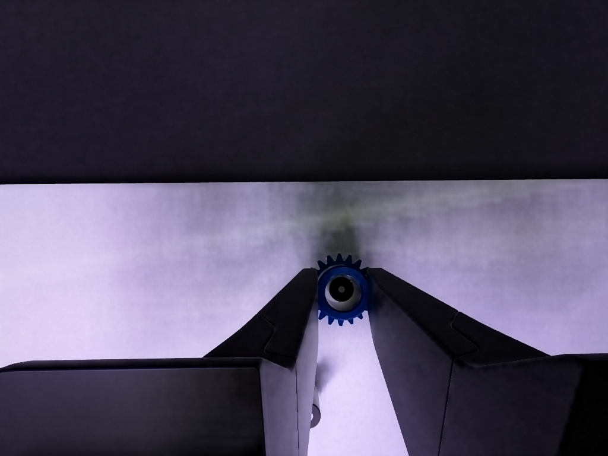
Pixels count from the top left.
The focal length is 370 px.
How far off is the spot at (502, 220) from the spot at (97, 193) in mm? Digits only.
Answer:
149
Quick one: depth of the spot at (97, 193) in mm? Digits only.
Answer:
136
Can you tell how far the spot at (502, 220) is from the camera in mm? Digits only.
Answer:
135
Estimate the distance from the camera to the spot at (161, 270). Give it in mm. Digits only.
Answer:
134
